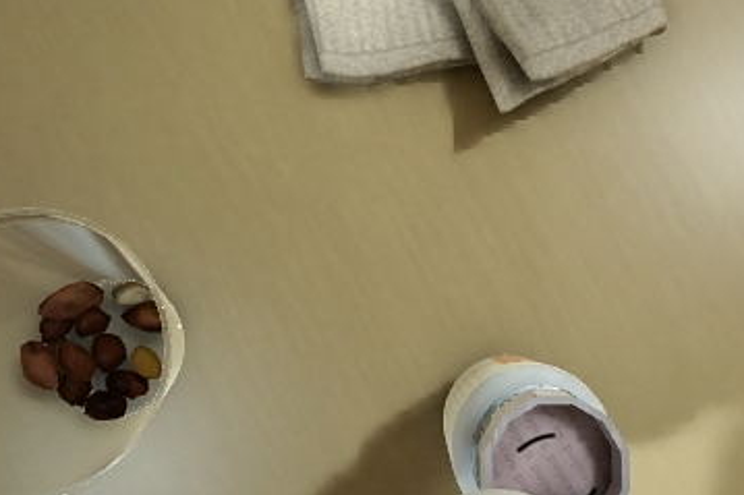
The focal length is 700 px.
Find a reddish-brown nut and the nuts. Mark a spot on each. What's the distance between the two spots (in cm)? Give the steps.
Reddish-brown nut: pixel (44, 363), depth ≈ 25.3 cm
Nuts: pixel (69, 311), depth ≈ 26.0 cm
Gap across the image ≈ 1.9 cm
Depth gap = 26.0 − 25.3 = 0.7 cm
Total distance = √(gap across the image² + depth gap²) = √(1.9² + 0.7²) = 2.0 cm
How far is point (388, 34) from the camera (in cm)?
27.7
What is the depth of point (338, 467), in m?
0.268
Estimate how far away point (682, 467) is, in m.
0.272
